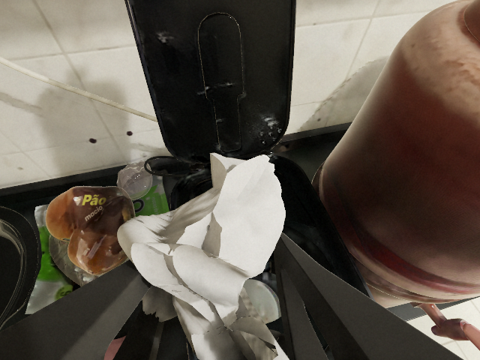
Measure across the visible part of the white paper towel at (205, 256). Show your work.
True size ≈ 4.2 cm
Edges: (130, 259), (270, 255)
Size in the image = √((270 - 130)² + (259 - 255)²) = 140 px
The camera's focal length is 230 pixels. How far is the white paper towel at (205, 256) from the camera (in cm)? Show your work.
Distance from the camera = focal length × true size / size in the image = 230 × 4.2 / 140 = 6.9 cm
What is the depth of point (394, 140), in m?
0.168
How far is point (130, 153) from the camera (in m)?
0.506
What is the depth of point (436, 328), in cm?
28.8
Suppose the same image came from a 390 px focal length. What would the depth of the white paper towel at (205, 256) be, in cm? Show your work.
Distance from the camera = focal length × true size / size in the image = 390 × 4.2 / 140 = 11.7 cm
